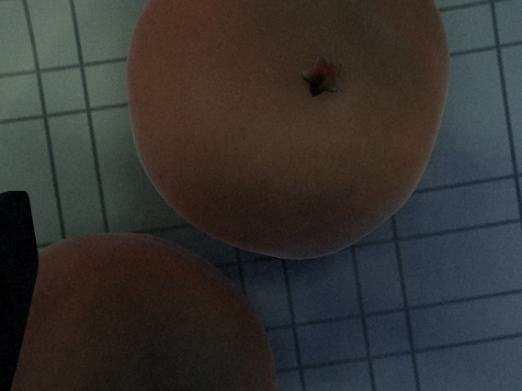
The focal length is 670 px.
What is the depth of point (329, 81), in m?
0.13
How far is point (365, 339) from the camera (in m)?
0.19
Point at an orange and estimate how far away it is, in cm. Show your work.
Pixel: (262, 59)
Edges: (127, 105), (444, 105)
Size in pixels = 444 - 127 = 317 px
Physical size ≈ 6.5 cm
Distance = focal length × physical size / size in pixels = 670 × 6.5 / 317 = 13.7 cm
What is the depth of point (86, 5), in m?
0.19
